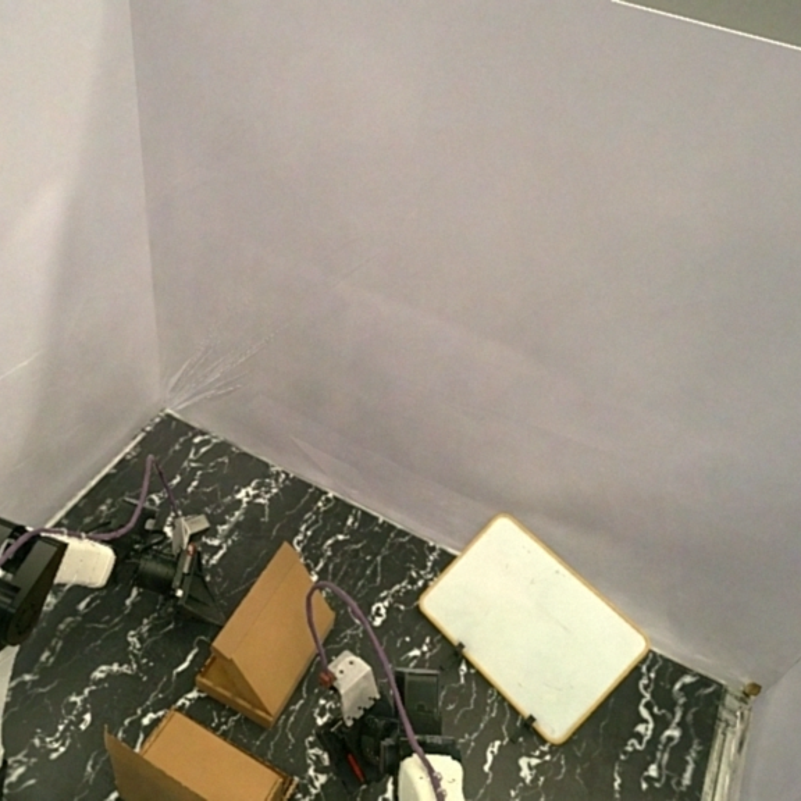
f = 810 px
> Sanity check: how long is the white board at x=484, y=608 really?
~30 cm.
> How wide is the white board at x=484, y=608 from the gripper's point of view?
~21 cm.
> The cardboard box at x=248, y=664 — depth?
~115 cm.
